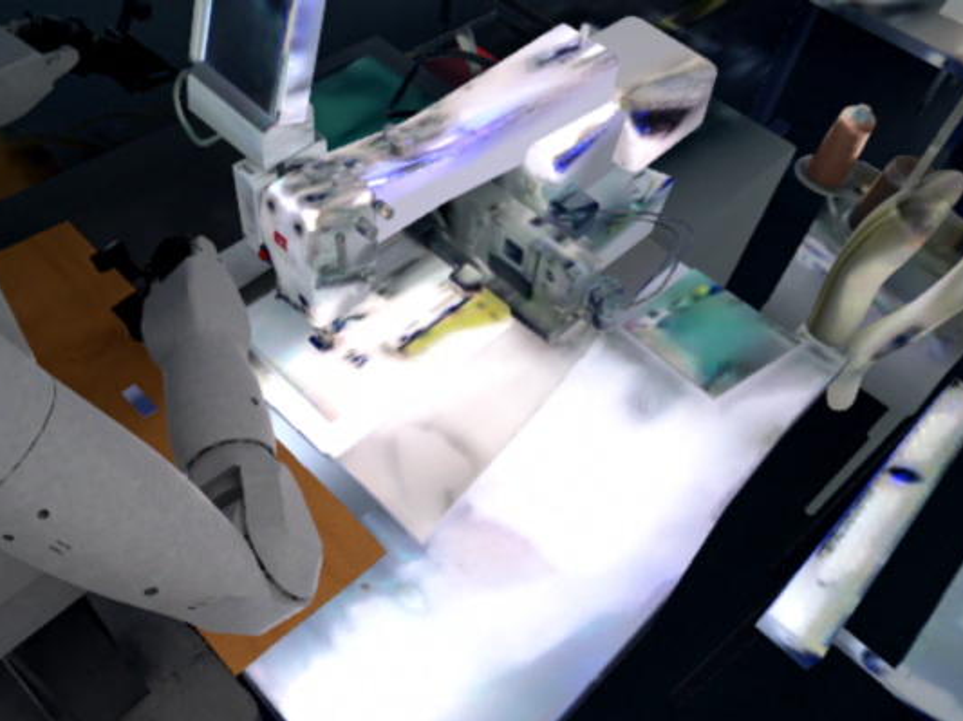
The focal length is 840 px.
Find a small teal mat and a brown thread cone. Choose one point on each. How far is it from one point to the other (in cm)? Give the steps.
Small teal mat: pixel (709, 322), depth ≈ 138.9 cm
Brown thread cone: pixel (839, 163), depth ≈ 147.8 cm
Gap across the image ≈ 38.4 cm
Depth gap = 147.8 − 138.9 = 8.9 cm
Straight-line distance = √(gap across the image² + depth gap²) = √(38.4² + 8.9²) = 39.4 cm
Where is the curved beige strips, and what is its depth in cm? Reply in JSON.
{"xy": [931, 201], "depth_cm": 118.5}
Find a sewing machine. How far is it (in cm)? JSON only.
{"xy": [483, 149], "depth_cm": 117.9}
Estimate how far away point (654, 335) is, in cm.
136.0
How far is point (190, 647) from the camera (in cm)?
163.4
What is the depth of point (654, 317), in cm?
138.4
